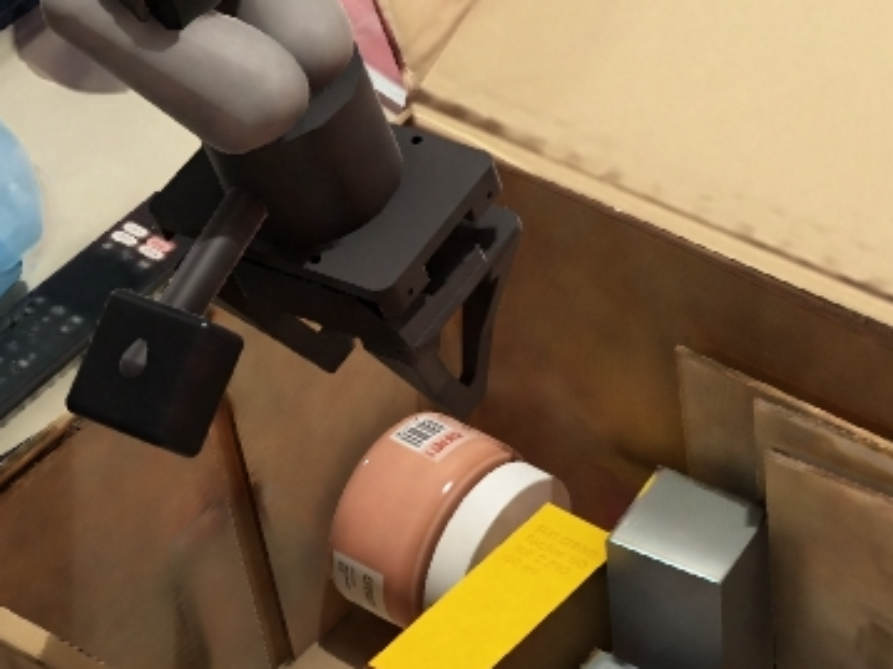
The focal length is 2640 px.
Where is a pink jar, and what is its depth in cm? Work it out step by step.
Position in the image: (371, 555)
Endpoints: (350, 600), (465, 425)
Apparent size = √((465 - 350)² + (600 - 425)²) = 209 px
True size ≈ 9.0 cm
Depth = focal length × true size / apparent size = 2640 × 9.0 / 209 = 113.7 cm
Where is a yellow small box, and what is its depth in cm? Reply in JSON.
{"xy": [493, 632], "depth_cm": 104.2}
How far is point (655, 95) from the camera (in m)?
1.062
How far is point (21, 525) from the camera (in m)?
0.953
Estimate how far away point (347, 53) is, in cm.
82.2
